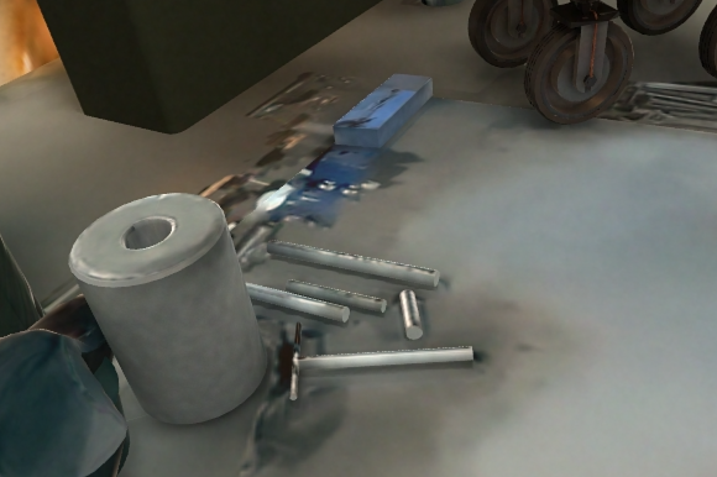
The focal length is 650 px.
Camera distance of the steel cylinder at (152, 286)?
(A) 41.2 cm (B) 63.9 cm (C) 154.0 cm (D) 99.2 cm
-> (B) 63.9 cm
Camera distance of the blue rectangular block at (399, 99)?
(A) 125.8 cm (B) 190.6 cm
-> (A) 125.8 cm
Edge to edge, how wide is the steel cylinder at (152, 286)?
(A) 3.6 cm (B) 34.9 cm (C) 7.7 cm (D) 16.4 cm
-> (D) 16.4 cm
Tell me how long the steel cylinder at (152, 286) is, end to end.
(A) 26.5 cm (B) 42.6 cm (C) 16.5 cm (D) 10.3 cm
-> (A) 26.5 cm
